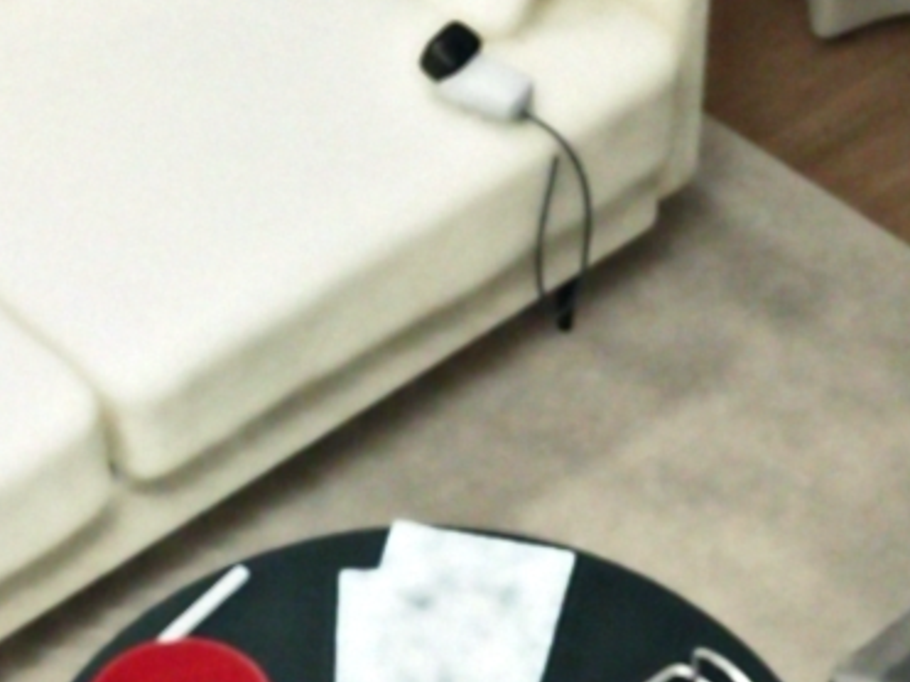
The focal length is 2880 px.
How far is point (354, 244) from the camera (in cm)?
286.3
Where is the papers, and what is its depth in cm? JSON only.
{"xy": [472, 678], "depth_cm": 243.4}
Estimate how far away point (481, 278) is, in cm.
300.7
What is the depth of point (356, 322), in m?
2.917
